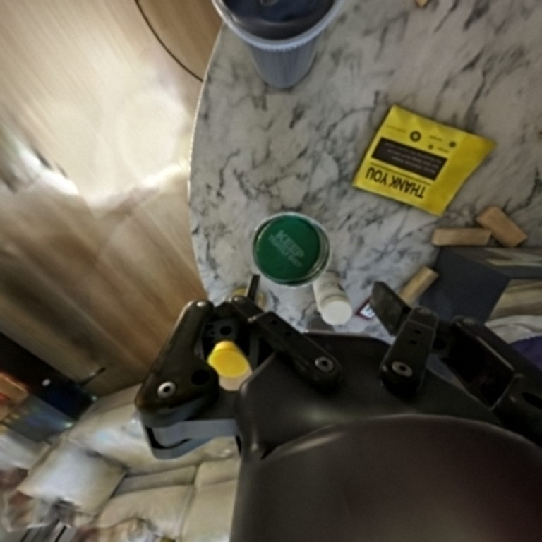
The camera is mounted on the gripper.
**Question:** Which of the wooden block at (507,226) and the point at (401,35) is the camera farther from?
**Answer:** The wooden block at (507,226).

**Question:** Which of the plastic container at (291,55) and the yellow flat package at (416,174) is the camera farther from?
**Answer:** The yellow flat package.

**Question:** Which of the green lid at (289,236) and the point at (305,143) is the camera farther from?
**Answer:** The point at (305,143).

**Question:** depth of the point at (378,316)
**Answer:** 14.3 cm.

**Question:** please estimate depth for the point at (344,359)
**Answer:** 8.0 cm.

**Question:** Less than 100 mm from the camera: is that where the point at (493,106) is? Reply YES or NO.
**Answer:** NO.

